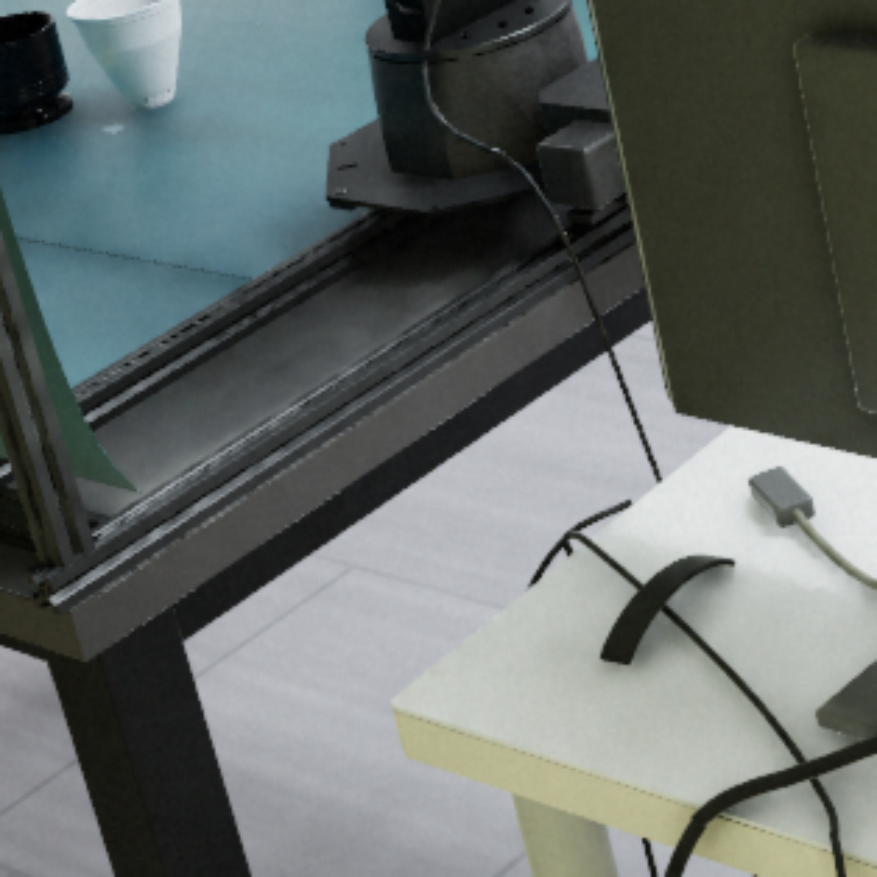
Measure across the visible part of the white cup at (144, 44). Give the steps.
Actual span ≈ 6.3 cm
Edge pixels: (86, 44), (178, 44)
Apparent span = 178 − 86 = 92 px
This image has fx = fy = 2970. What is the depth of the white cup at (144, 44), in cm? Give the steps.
Distance = focal length × actual span / apparent span = 2970 × 6.3 / 92 = 203.4 cm
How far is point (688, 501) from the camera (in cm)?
140.4
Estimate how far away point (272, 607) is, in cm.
290.0
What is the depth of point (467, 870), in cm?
241.4
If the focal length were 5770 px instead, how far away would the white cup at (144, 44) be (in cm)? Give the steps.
Distance = focal length × actual span / apparent span = 5770 × 6.3 / 92 = 395.1 cm
